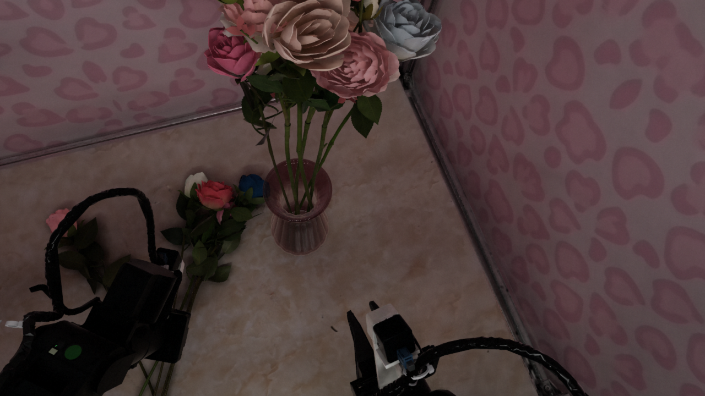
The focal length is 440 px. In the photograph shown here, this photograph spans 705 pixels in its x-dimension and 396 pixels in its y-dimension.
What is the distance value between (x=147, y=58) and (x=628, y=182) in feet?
2.47

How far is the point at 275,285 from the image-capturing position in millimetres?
785

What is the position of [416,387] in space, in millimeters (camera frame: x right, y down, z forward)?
(68, 201, 462)

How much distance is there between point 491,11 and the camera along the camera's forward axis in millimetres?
691

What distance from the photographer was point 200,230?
0.74m

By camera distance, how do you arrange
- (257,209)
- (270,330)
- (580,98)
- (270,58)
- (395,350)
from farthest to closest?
(257,209) → (270,330) → (580,98) → (395,350) → (270,58)

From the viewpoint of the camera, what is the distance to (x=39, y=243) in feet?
2.53

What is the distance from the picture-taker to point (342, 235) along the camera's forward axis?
0.83m

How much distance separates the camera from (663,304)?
1.782 ft

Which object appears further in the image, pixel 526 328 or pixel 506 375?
pixel 526 328

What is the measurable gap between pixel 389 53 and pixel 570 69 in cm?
31.6

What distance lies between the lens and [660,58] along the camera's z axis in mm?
457

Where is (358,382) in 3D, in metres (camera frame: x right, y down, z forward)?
(0.007, 0.208, 0.491)

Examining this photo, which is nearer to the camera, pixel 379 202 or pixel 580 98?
pixel 580 98

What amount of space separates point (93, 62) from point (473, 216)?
0.75m

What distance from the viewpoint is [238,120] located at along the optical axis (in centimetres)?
89.5

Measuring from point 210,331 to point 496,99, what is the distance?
63.0 cm
